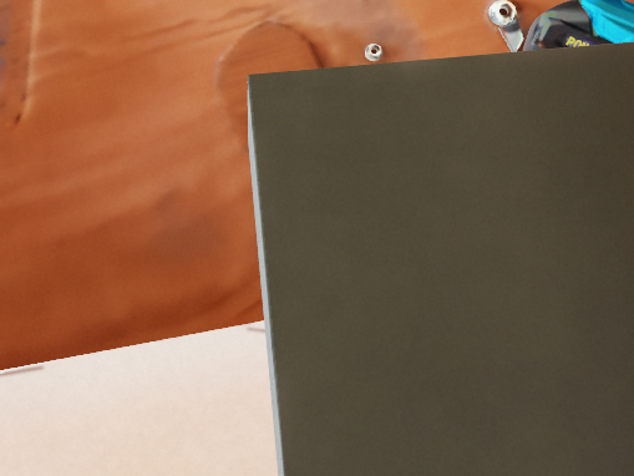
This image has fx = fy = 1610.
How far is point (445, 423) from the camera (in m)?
0.654
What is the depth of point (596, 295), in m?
0.664
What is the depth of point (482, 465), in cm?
65.0
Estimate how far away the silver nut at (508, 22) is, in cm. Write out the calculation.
True size ≈ 3.5 cm
Endpoints: (495, 1), (521, 42)
Size in the image = sqrt((521 - 495)^2 + (42 - 1)^2) = 49 px
Depth = focal length * true size / size in the image = 1610 * 3.5 / 49 = 115.0 cm
